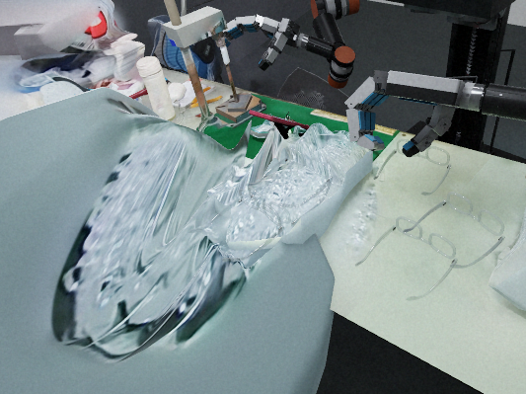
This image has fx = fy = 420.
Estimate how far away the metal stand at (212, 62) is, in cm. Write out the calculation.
Physical size ~ 32.0 cm
Endpoints: (196, 10), (234, 128)
Apparent size = sqrt((234 - 196)**2 + (128 - 10)**2) = 124 px
Depth = focal length * physical size / apparent size = 420 * 32.0 / 124 = 108.4 cm
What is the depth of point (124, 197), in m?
0.888
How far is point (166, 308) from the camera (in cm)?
75.5
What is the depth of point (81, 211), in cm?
84.3
